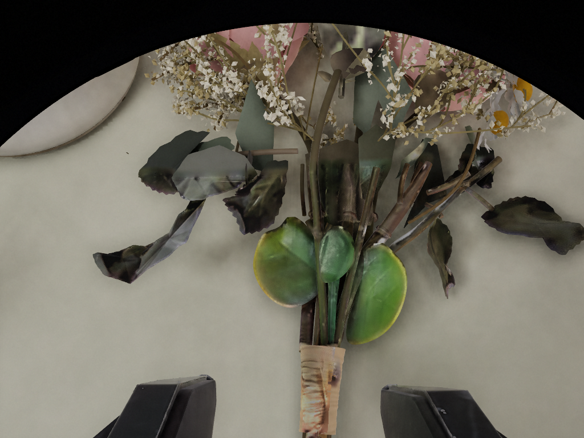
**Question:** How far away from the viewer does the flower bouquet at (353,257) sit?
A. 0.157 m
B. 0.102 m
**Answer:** A

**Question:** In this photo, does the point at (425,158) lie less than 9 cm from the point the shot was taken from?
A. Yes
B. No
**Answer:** B

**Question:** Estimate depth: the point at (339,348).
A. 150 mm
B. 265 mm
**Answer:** A

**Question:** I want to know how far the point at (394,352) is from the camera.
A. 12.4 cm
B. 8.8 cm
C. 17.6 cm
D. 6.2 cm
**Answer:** C

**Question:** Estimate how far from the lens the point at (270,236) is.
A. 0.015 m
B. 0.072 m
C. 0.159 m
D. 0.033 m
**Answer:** C

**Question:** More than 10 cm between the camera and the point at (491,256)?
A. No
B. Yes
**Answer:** B

